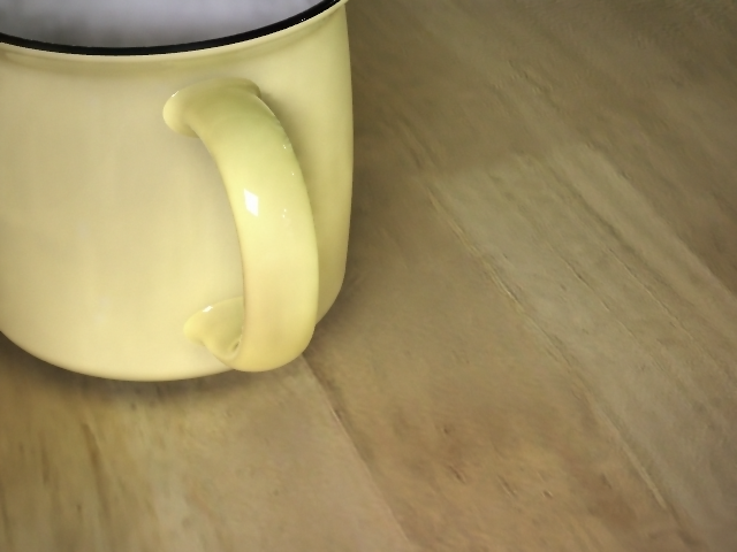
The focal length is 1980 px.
Estimate depth: the spot at (504, 253). I need it in centimetres. -> 47.8 cm
Estimate depth: the spot at (2, 527). I need it in centimetres. -> 39.3 cm
Estimate depth: the spot at (238, 101). I need it in centimetres. -> 38.1 cm
Estimate depth: the spot at (354, 473). I need it in centimetres. -> 40.7 cm
